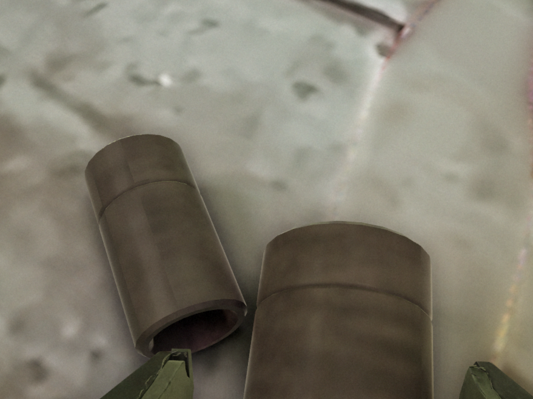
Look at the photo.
(1) Please work out how wide the dark socket at pixel [166, 220] is. Tell me briefly.
Solution: Somewhere near 21 millimetres.
(2) What's the end-to-end length of the dark socket at pixel [166, 220]? Tell me briefly.
Solution: Estimated 46 millimetres.
